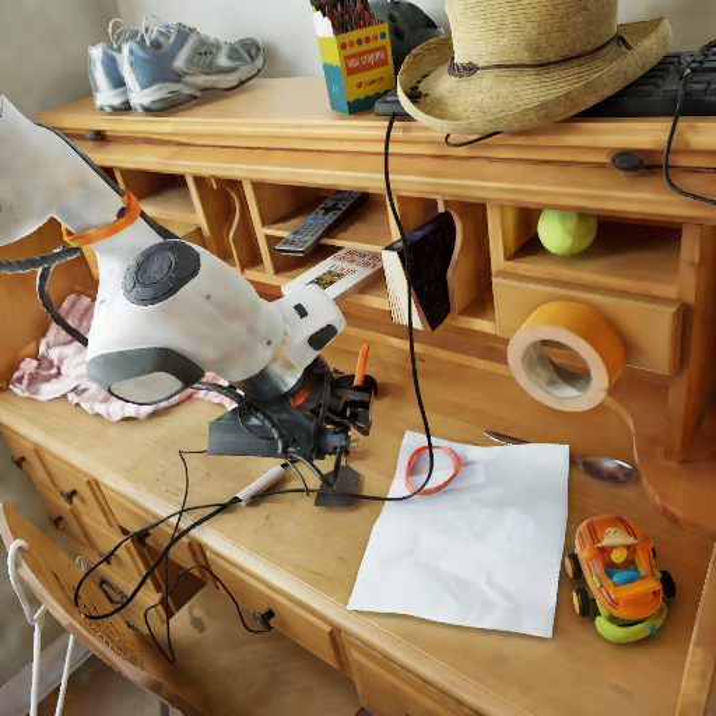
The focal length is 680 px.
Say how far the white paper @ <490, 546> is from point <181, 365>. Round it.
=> ~40 centimetres
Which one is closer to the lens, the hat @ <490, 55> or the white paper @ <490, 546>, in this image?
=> the hat
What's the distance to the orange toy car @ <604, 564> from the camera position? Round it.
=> ~69 centimetres
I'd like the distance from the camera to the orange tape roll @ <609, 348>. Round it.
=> ~71 centimetres
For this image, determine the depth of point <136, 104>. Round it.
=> ~101 centimetres
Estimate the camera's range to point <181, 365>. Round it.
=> ~61 centimetres
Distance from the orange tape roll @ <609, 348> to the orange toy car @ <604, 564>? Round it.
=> ~22 centimetres
